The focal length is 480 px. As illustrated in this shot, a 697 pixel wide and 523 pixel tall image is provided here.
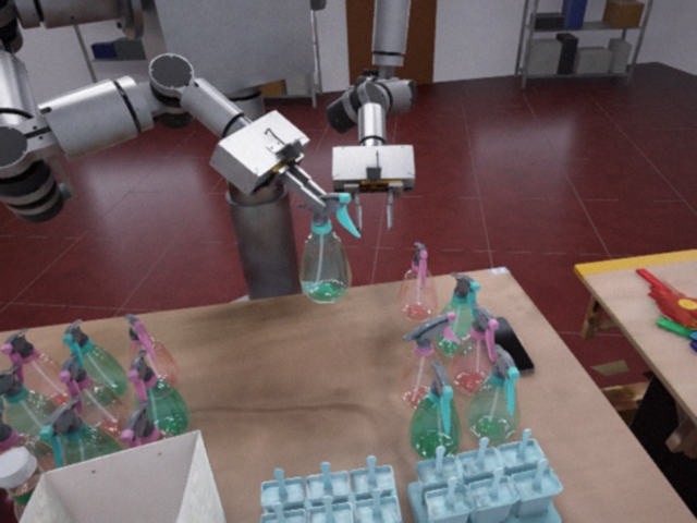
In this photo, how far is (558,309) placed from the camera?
2155mm

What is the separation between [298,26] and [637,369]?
5.744 ft

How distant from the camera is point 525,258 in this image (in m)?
2.48

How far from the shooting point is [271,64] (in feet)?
3.30

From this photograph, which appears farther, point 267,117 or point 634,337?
point 634,337

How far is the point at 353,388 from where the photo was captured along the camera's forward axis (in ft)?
2.99

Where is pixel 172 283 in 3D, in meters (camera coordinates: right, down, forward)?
(-0.907, 0.115, 2.464)

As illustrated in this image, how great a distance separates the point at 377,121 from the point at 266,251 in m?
0.49

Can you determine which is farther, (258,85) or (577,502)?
(258,85)

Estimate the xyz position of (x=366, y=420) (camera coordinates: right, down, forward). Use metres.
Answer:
(0.032, 0.283, 0.854)

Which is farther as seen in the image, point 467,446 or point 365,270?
point 365,270

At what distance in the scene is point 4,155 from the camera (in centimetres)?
63.9

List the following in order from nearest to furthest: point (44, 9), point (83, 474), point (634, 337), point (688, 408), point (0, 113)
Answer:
point (83, 474) < point (0, 113) < point (44, 9) < point (688, 408) < point (634, 337)

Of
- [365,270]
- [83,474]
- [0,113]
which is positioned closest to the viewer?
[83,474]

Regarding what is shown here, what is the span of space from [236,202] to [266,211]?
77mm

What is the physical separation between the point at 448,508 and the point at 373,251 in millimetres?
2010

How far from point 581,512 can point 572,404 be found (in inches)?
7.84

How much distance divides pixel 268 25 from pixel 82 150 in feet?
1.57

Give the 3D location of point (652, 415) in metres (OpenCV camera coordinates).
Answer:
(0.790, 0.400, 1.241)

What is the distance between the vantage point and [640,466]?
75.6 cm

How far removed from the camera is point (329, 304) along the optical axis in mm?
1116

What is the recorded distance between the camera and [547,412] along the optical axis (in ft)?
2.78

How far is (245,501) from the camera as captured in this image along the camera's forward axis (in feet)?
2.44
